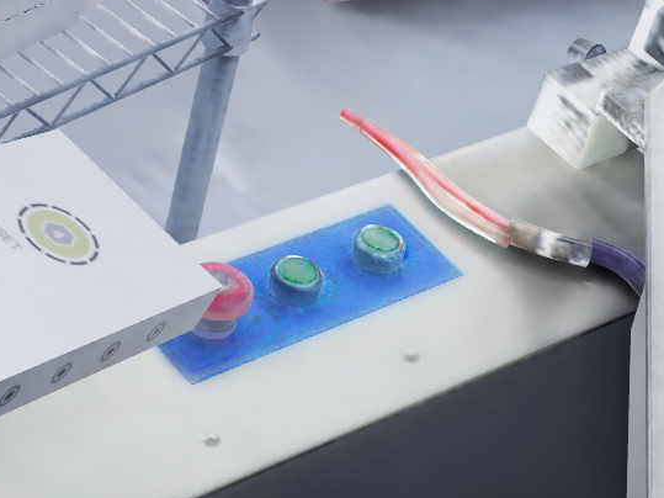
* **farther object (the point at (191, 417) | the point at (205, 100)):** point at (205, 100)
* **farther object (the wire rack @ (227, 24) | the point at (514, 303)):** wire rack @ (227, 24)
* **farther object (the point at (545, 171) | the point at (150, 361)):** point at (545, 171)
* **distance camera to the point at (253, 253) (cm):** 107
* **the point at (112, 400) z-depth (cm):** 96
